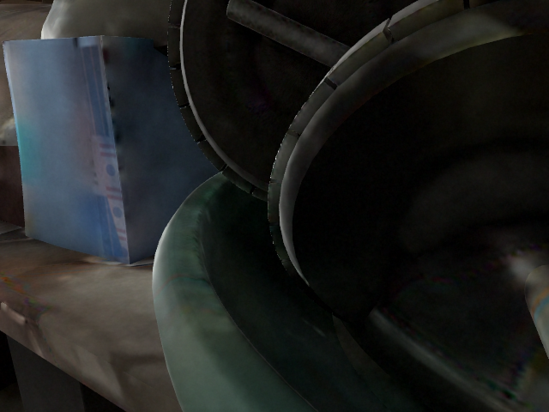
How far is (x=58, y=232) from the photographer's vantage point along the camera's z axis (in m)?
0.341

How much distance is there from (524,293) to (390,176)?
0.052 metres

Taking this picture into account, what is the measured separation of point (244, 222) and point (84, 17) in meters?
0.221

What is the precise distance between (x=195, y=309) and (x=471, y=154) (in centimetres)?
8.9

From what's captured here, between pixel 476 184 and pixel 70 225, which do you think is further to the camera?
pixel 70 225

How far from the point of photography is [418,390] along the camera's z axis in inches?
6.19

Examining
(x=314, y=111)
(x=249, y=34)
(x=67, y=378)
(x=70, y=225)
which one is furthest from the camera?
(x=70, y=225)

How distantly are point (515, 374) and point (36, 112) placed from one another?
1.142 ft

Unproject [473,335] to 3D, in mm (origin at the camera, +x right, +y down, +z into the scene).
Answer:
(61, 40, 127)

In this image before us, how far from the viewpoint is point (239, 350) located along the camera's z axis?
8.0 centimetres

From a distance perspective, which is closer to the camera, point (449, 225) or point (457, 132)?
point (457, 132)

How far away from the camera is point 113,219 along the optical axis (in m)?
0.301

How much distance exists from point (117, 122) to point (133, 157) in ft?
0.089

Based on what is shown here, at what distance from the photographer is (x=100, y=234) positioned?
314 millimetres

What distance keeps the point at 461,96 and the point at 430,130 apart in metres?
0.011

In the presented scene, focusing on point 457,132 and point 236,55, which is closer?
point 457,132

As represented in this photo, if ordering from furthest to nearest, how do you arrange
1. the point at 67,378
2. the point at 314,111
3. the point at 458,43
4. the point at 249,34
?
the point at 67,378
the point at 249,34
the point at 314,111
the point at 458,43

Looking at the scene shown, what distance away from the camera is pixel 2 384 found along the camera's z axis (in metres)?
0.480

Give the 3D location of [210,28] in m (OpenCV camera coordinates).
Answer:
(-0.028, -0.079, 0.182)

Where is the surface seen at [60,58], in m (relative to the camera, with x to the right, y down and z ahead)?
(-0.149, -0.103, 0.287)

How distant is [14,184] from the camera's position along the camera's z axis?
1.766 ft

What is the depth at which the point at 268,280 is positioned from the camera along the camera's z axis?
7.62 inches

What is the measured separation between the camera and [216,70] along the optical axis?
186 mm
